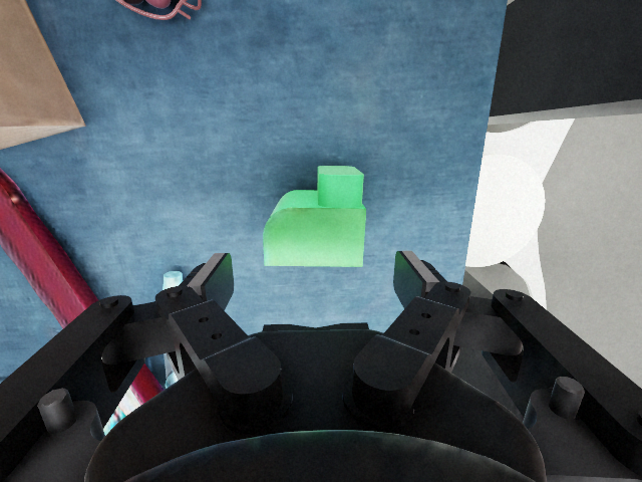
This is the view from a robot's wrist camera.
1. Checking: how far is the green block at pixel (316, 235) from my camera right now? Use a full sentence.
Relative to the camera, the green block at pixel (316, 235) sits at a depth of 0.183 metres.
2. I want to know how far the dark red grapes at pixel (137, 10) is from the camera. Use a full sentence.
The z-distance from the camera to the dark red grapes at pixel (137, 10) is 0.179 metres.
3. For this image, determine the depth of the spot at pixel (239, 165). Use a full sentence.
From the lens, the spot at pixel (239, 165) is about 0.229 metres away.
